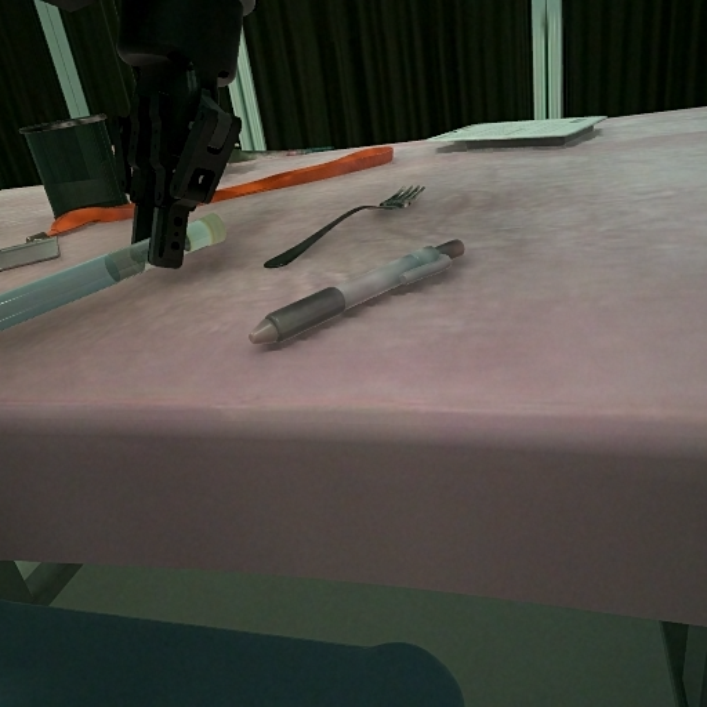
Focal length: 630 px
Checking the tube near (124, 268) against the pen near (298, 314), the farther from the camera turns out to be the tube.
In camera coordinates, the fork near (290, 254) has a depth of 0.431 metres.
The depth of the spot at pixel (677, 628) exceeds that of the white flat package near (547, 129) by 0.197 metres.
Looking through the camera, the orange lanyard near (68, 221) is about 0.651 metres away.
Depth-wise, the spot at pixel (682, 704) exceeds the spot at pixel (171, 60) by 0.404 metres.
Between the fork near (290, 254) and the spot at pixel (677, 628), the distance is 0.812 metres.
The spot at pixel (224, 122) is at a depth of 0.368 metres.
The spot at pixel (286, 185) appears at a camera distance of 0.681 metres.
